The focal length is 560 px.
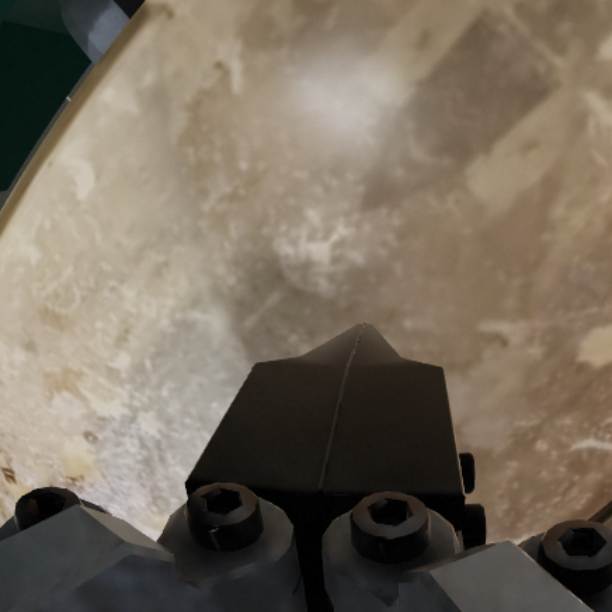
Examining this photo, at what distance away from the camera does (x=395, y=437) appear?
0.06 metres

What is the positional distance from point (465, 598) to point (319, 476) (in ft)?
0.08

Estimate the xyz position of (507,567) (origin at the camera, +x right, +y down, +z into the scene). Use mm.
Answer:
(10, 15, 27)

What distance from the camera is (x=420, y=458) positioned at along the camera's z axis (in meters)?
0.05

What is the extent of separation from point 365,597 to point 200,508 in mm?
13

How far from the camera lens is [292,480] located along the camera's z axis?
4.9 cm

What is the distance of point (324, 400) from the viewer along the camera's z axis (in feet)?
0.21

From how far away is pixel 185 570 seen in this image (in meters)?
0.04

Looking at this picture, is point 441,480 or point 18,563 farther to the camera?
point 441,480

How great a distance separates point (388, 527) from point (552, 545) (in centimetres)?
1.1

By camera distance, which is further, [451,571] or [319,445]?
[319,445]

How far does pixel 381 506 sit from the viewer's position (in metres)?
0.04

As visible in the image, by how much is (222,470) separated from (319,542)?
11mm

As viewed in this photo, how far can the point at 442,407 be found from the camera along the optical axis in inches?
2.35

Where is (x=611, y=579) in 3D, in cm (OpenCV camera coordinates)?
(1.8, 1.9, 3.0)

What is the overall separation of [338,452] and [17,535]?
3.1 cm

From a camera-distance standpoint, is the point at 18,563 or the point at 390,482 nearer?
the point at 18,563

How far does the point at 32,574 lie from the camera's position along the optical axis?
0.03 meters

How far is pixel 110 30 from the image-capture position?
58.0 centimetres

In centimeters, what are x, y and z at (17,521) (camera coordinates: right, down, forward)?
(-2.1, 1.7, 3.6)
